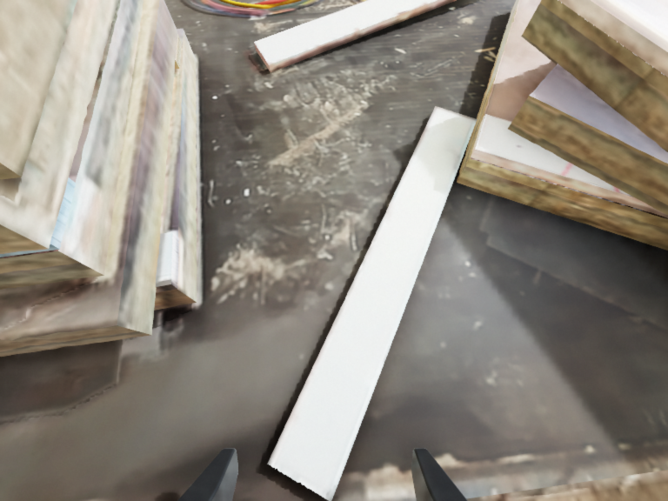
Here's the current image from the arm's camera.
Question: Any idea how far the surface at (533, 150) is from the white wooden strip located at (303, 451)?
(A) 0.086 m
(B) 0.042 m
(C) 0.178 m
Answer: C

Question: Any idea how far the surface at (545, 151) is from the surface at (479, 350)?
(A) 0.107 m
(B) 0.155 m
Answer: A

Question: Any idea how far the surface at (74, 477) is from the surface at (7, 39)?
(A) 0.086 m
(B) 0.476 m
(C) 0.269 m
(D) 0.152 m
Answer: D

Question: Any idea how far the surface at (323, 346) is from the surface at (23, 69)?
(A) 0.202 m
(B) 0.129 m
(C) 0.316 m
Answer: B

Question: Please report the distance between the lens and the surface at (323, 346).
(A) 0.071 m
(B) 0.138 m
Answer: B

